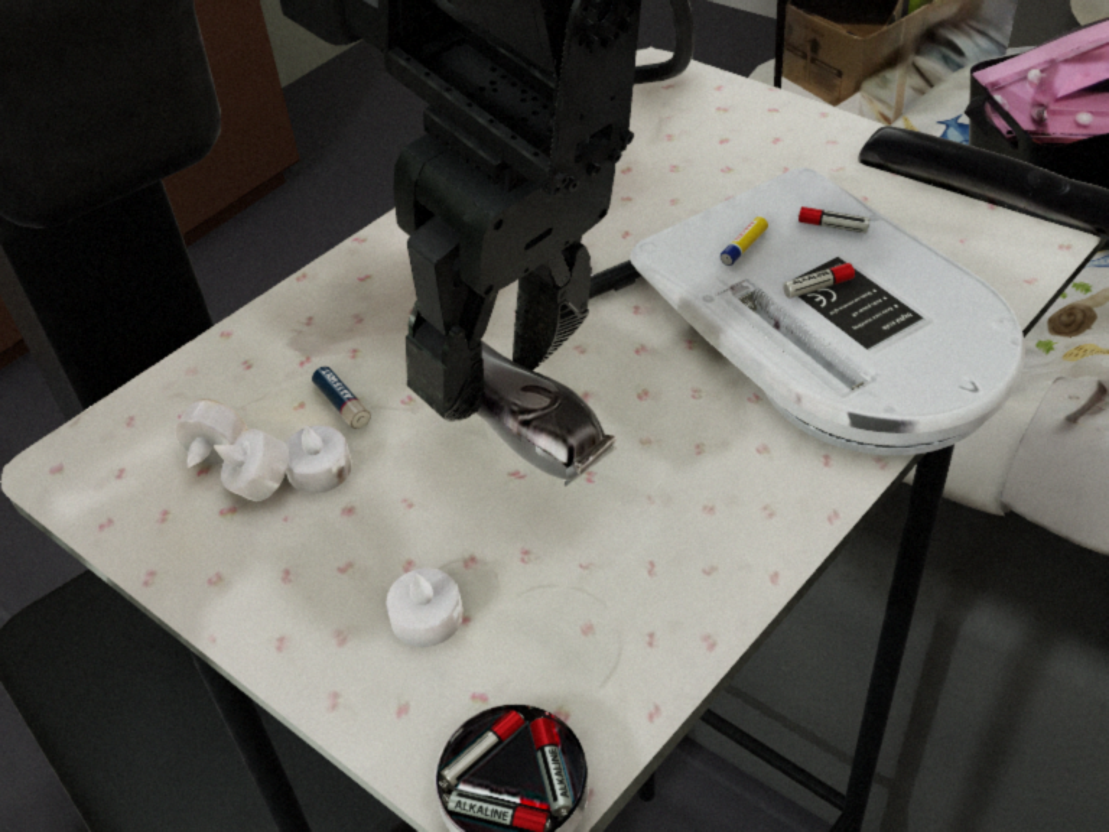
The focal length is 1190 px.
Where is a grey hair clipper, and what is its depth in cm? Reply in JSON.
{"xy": [552, 432], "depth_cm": 58.0}
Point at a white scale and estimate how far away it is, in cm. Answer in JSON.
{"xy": [907, 304], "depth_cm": 69.7}
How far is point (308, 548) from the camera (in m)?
0.640
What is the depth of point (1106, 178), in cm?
123.5
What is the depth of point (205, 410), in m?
0.668
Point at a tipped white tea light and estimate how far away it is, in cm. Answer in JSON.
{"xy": [214, 419], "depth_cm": 66.6}
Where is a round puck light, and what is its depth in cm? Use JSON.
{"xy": [507, 780], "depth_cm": 51.7}
